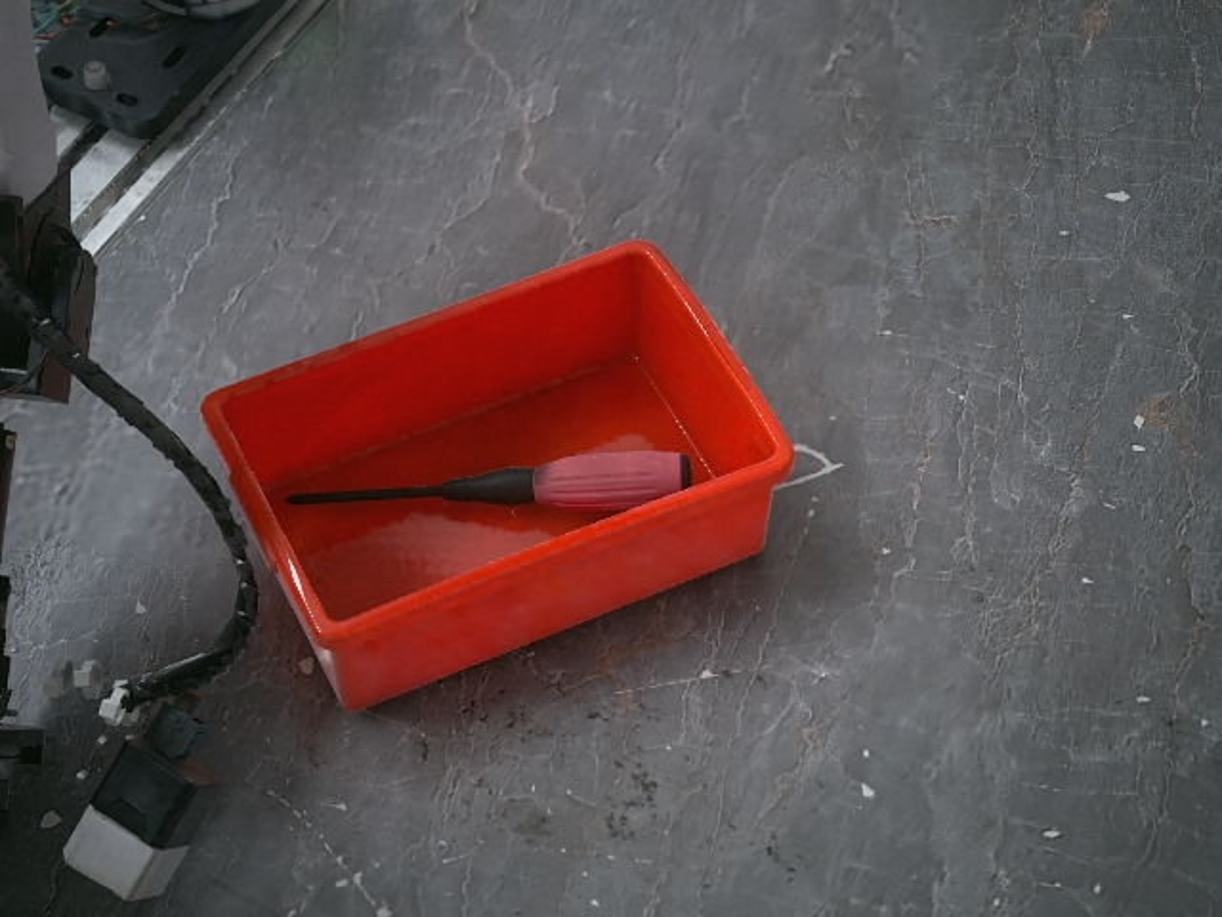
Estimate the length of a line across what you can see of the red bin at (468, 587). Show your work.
True size ≈ 20.4 cm
Edges: (263, 559), (746, 368)
Apparent size = √((746 − 263)² + (559 − 368)²) = 519 px
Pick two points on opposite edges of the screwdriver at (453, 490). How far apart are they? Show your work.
True size ≈ 16.5 cm
Edges: (284, 500), (692, 476)
Apparent size = √((692 − 284)² + (500 − 476)²) = 409 px
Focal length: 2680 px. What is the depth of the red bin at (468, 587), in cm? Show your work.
Depth = focal length × true size / apparent size = 2680 × 20.4 / 519 = 105.3 cm
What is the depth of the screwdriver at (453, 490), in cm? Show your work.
Depth = focal length × true size / apparent size = 2680 × 16.5 / 409 = 108.1 cm
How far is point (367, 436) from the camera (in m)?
1.095
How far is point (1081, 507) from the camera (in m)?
1.086
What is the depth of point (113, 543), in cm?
107.5
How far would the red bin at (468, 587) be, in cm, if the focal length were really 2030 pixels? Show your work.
Depth = focal length × true size / apparent size = 2030 × 20.4 / 519 = 79.8 cm
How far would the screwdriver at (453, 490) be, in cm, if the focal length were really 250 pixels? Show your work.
Depth = focal length × true size / apparent size = 250 × 16.5 / 409 = 10.1 cm
